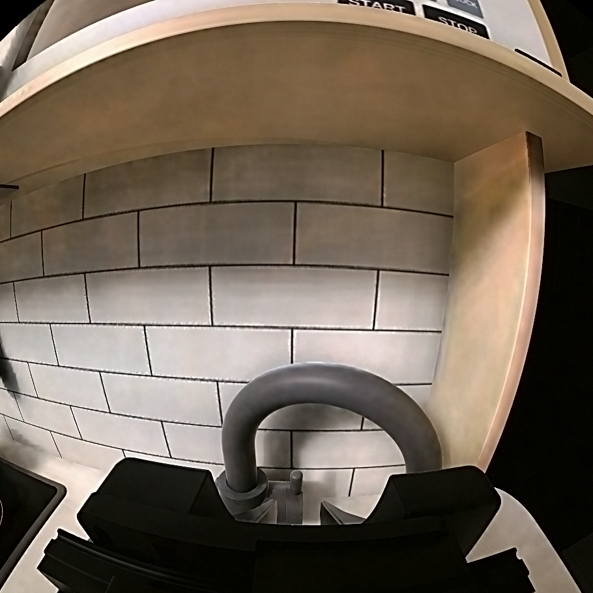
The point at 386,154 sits 204 mm from the gripper's fingertips.
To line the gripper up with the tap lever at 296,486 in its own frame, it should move 2 mm left and 12 mm down.
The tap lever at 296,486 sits 29 mm from the gripper's fingertips.
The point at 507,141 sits 211 mm from the gripper's fingertips.
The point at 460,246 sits 172 mm from the gripper's fingertips.
